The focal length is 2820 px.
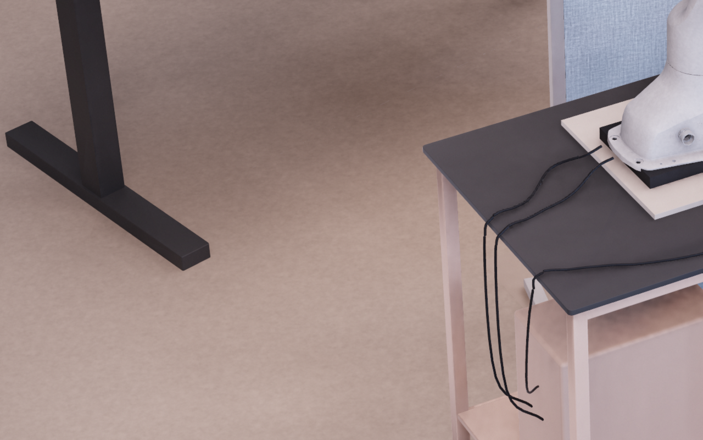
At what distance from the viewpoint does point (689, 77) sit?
449.3 cm

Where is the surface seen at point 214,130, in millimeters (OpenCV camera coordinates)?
(-296, -194, 6099)

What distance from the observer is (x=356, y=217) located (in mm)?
5786

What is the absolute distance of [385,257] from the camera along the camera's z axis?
18.574 feet

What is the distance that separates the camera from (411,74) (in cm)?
623.3

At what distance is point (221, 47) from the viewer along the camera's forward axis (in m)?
6.38

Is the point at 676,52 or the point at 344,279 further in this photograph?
the point at 344,279

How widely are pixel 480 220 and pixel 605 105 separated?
103.4 cm

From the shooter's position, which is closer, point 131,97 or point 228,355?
point 228,355

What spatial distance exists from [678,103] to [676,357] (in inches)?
16.35

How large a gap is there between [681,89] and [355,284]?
1250 mm

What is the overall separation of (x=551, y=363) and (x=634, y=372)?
143 mm

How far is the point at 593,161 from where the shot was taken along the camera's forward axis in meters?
4.61

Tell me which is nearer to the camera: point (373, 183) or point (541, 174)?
point (541, 174)

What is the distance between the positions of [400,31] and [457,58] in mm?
181

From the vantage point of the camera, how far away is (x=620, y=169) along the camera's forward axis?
4565 mm

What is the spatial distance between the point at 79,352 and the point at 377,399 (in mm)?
609

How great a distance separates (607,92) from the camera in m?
4.78

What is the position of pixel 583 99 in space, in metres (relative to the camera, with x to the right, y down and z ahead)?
(0.392, -0.204, 4.767)

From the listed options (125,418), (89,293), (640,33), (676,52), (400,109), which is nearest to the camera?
(676,52)

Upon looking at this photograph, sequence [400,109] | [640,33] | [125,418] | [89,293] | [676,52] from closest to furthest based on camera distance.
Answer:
1. [676,52]
2. [640,33]
3. [125,418]
4. [89,293]
5. [400,109]

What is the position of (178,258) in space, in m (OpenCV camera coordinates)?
(-0.346, 0.077, 5.660)

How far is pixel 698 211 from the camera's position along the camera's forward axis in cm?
447.0
